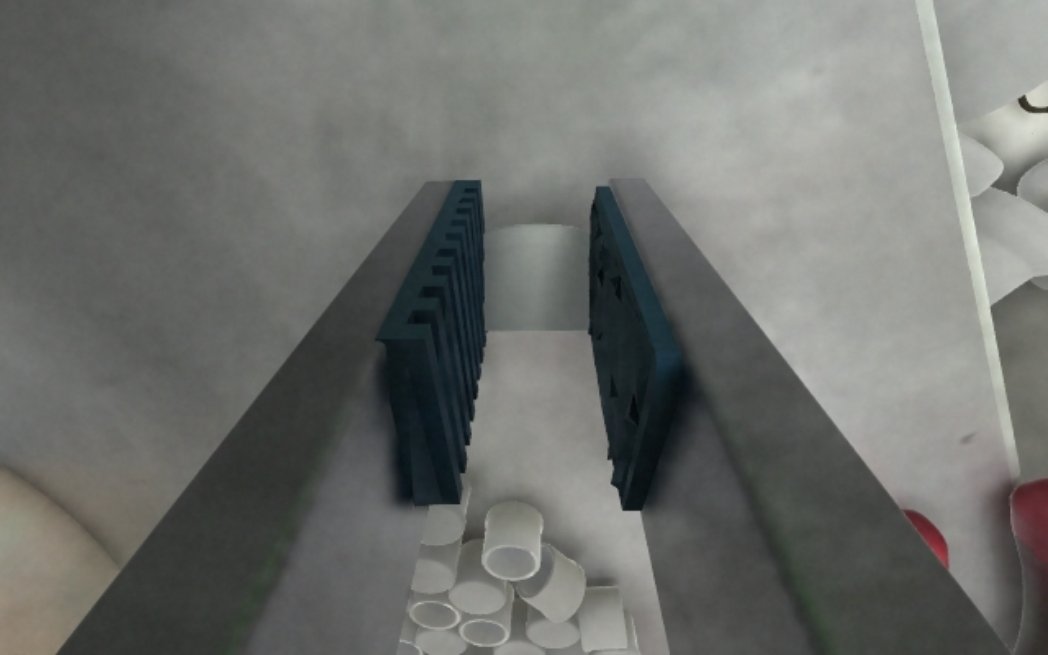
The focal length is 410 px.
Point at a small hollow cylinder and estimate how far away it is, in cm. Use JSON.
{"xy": [516, 295], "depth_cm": 6.4}
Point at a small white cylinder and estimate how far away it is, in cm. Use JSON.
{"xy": [562, 595], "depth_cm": 14.1}
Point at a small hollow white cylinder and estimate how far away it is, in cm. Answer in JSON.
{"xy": [436, 613], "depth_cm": 16.0}
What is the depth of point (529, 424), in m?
0.129
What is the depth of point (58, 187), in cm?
10.2
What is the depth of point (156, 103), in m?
0.092
